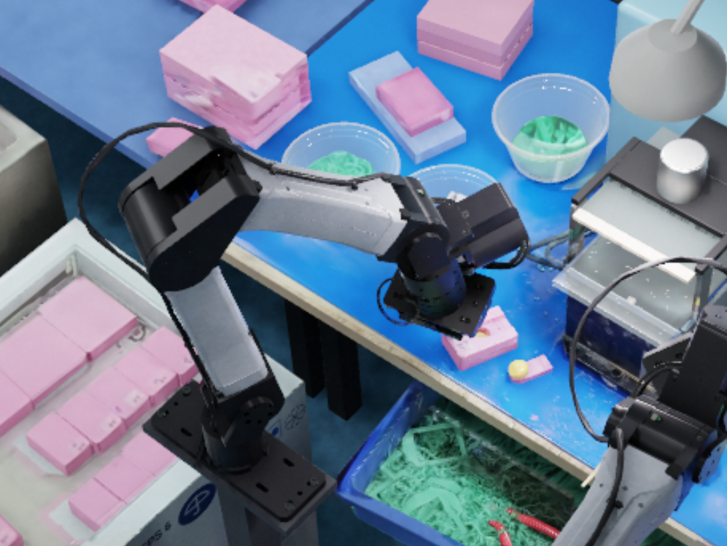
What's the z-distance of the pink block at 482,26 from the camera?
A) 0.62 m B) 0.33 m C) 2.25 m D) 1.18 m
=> C
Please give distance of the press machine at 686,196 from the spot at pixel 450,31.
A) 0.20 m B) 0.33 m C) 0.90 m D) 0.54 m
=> D
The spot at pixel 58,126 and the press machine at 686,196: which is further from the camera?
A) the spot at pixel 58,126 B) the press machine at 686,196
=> A
